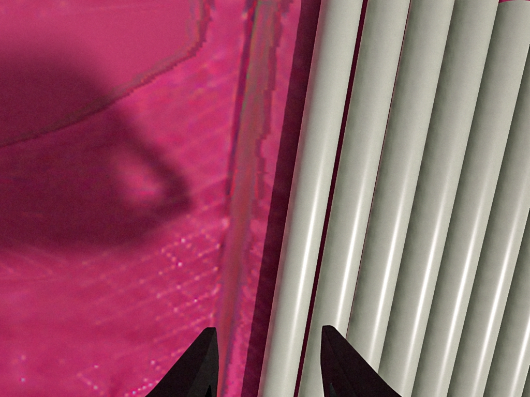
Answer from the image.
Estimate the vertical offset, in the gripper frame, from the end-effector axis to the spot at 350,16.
For the arm to point straight at the spot at 350,16, its up/down shift in the gripper's frame is 0.090 m up.
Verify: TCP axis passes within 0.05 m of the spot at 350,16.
Nope.
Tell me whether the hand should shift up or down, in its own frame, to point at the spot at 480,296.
In gripper coordinates, pointing straight at the spot at 480,296 requires the gripper to move down.
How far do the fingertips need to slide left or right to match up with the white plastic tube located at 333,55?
Roughly 0.027 m to the right for the white plastic tube located at 333,55.
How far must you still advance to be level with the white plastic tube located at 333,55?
Roughly 0.083 m ahead of the tips.
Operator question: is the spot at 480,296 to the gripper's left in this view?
Nope.
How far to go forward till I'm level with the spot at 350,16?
Still 0.088 m.
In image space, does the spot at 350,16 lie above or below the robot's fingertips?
In the image, the spot at 350,16 is above the robot's fingertips.
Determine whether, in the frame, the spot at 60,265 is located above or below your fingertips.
The spot at 60,265 appears above the fingertips in the frame.
